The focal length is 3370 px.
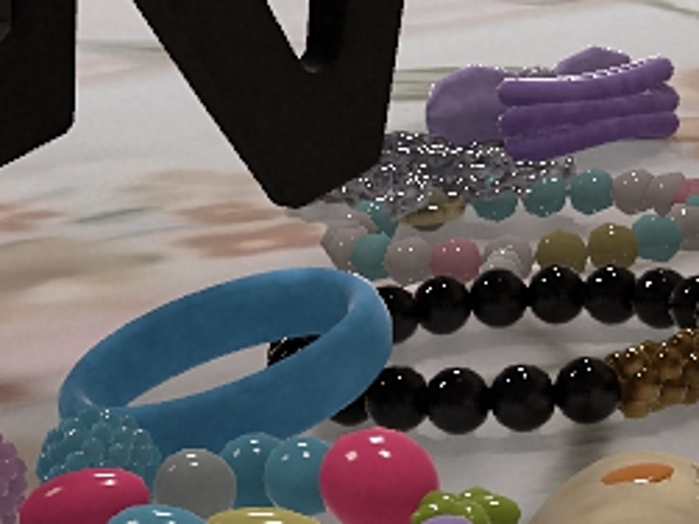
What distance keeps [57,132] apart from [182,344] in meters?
0.031

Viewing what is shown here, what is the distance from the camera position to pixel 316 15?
1.227 feet

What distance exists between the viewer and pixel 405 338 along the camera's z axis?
0.443m

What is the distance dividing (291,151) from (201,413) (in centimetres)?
3.4

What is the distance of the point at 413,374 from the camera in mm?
398

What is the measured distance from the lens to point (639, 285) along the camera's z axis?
1.438 feet

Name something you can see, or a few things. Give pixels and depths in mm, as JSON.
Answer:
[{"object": "pastel bead bracelet", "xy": [346, 238], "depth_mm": 486}, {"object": "silver chain necklace", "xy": [466, 165], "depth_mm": 518}, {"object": "black bead bracelet", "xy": [575, 386], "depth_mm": 392}]

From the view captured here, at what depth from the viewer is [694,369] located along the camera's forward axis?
39.8cm

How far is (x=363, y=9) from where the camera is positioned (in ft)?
1.220

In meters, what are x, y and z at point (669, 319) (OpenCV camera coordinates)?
(0.041, 0.007, 0.437)

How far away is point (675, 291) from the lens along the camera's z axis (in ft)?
1.420

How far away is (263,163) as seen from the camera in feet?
1.211

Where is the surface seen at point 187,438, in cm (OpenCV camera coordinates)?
(-1.8, 2.0, 38.3)

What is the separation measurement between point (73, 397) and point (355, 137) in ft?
0.158
